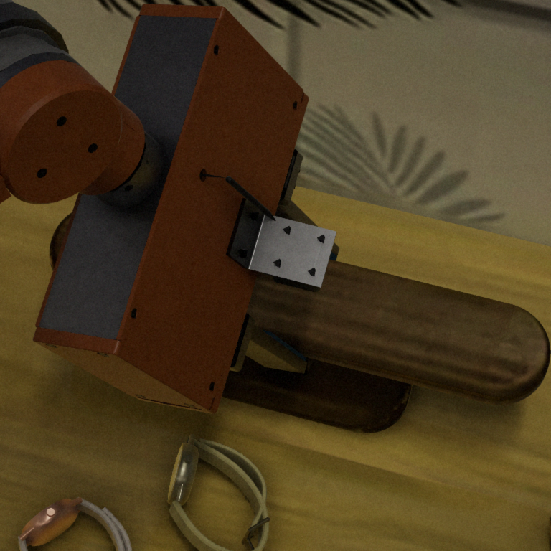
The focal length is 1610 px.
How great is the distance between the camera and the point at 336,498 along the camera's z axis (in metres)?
0.820

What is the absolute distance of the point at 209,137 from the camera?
27.07 inches

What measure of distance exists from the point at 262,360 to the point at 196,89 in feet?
0.574

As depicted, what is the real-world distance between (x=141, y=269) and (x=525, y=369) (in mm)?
226

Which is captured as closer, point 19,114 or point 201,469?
point 19,114

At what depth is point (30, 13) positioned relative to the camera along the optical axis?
539 mm

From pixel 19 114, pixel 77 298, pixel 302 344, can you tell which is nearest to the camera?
pixel 19 114

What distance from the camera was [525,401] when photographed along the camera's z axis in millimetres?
855

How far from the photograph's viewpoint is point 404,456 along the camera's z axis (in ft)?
2.739

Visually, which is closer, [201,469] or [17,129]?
[17,129]

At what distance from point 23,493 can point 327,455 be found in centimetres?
15.7

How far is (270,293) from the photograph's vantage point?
809 millimetres

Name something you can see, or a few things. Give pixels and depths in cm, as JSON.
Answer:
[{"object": "beige band watch", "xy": [237, 467], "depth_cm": 81.2}, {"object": "white band watch", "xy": [52, 524], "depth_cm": 78.1}]

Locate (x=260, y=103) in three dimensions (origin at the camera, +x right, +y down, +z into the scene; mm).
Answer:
(-7, -77, 720)

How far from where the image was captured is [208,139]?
2.253ft

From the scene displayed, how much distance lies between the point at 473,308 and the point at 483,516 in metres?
0.107

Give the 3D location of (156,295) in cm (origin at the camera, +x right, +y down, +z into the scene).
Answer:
(-4.9, 0.8, 66.7)

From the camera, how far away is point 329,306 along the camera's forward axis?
805mm
